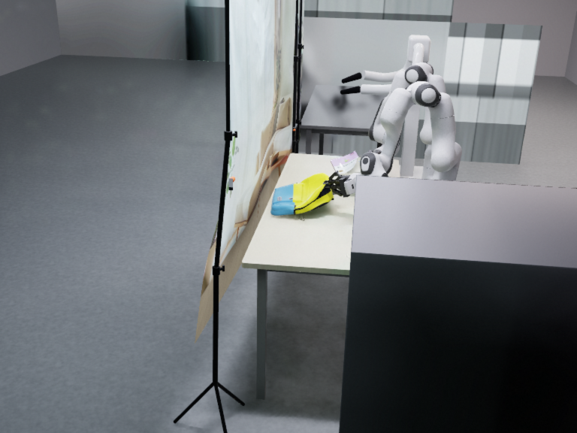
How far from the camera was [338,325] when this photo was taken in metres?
3.733

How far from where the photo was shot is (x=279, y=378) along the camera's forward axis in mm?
3262

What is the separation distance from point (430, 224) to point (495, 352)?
37.7cm

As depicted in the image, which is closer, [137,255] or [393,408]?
[393,408]

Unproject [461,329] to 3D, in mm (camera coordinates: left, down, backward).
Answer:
(-445, 291, -1685)

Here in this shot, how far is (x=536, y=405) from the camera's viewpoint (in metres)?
1.745

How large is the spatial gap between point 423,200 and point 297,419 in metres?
1.440

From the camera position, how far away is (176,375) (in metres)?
3.265

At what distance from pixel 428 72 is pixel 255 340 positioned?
1.703 metres

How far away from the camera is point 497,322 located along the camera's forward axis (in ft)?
5.464

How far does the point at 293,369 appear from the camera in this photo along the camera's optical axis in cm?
333.4

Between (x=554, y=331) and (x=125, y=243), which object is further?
(x=125, y=243)

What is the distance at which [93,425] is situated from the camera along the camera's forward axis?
9.574 ft

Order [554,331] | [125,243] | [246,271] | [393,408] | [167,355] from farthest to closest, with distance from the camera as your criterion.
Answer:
[125,243] > [246,271] > [167,355] > [393,408] > [554,331]

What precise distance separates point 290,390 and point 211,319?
78.0cm

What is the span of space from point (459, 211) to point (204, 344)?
6.555ft

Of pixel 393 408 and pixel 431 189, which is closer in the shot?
pixel 393 408

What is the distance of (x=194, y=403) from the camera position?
9.438 ft

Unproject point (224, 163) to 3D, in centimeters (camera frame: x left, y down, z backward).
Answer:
(24.3, -20.0, -248.1)

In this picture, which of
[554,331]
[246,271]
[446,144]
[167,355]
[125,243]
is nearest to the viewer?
[554,331]

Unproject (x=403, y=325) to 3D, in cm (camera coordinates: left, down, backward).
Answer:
(-29.7, 28.4, -170.1)

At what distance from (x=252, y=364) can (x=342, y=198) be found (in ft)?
3.233

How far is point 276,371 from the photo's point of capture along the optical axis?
10.870 feet
